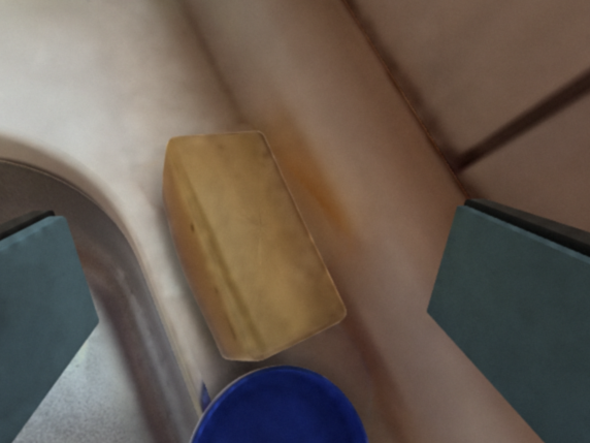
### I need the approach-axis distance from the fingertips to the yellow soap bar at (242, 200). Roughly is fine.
5 centimeters

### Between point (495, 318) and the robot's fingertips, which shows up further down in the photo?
Point (495, 318)

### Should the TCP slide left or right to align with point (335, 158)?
Right

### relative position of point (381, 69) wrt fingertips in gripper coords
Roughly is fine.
5 centimeters right; 5 centimeters up; 8 centimeters forward

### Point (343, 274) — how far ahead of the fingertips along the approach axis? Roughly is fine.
7 centimeters

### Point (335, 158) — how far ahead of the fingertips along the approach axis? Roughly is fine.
9 centimeters

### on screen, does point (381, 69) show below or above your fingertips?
Above

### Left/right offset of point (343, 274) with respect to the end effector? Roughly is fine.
5 centimeters right

